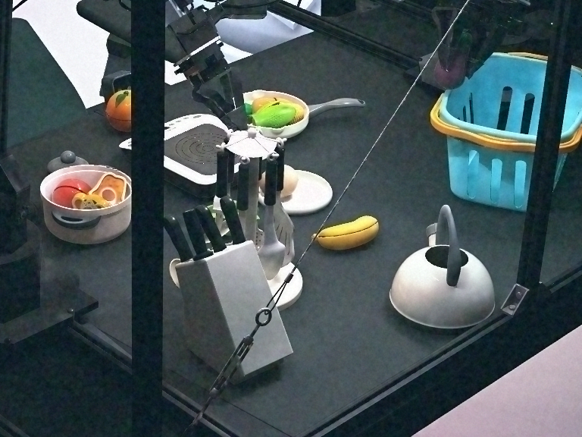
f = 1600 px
Operator: How far away does pixel x=150, y=53 sit from the point where this was shot? Use feet. Format: JSON
Robot: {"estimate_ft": 4.2}
Operator: What's the camera's distance to the toy banana at x=360, y=234? Use feet. Format: JSON
Robot: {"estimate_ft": 6.6}
Operator: Along the viewing direction, how far away is the black handled kitchen utensil at x=243, y=183? Use feet. Format: JSON
Robot: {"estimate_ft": 6.0}
Operator: quick q: pixel x=253, y=234 farther from cam than pixel x=177, y=89? Format: JSON
Robot: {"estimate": false}
Operator: Need depth of the white kettle at x=442, y=290 from the camera. Use feet. Format: JSON
Robot: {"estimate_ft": 6.1}
Operator: distance camera the toy eggplant at x=449, y=79
Use feet. Format: JSON
Robot: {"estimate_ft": 6.9}
Operator: What distance separates pixel x=474, y=247 from the camera? Use feet. Format: JSON
Robot: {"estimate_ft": 6.8}
Operator: Measure how far pixel x=502, y=33 and the white kettle at x=442, y=290 are from each other. Use feet. Format: JSON
Robot: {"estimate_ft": 1.4}
